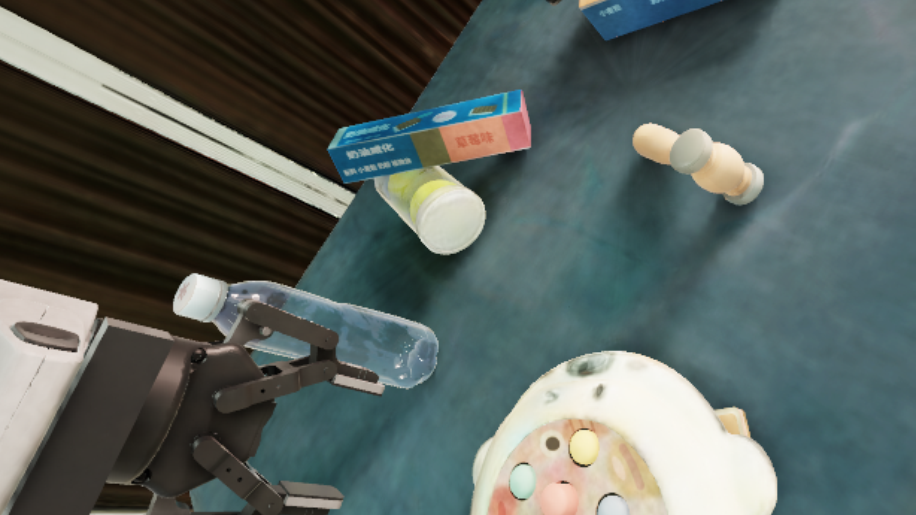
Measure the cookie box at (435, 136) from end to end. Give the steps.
Actual span ≈ 21.5 cm
Edges: (332, 159), (528, 117)
Apparent span = √((528 − 332)² + (159 − 117)²) = 200 px
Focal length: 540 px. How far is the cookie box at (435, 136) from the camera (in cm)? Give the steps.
Distance from the camera = focal length × actual span / apparent span = 540 × 21.5 / 200 = 58.0 cm
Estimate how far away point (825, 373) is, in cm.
34.7
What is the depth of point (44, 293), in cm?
26.5
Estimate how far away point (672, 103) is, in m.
0.51
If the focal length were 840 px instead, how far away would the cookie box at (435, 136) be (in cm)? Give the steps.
Distance from the camera = focal length × actual span / apparent span = 840 × 21.5 / 200 = 90.3 cm
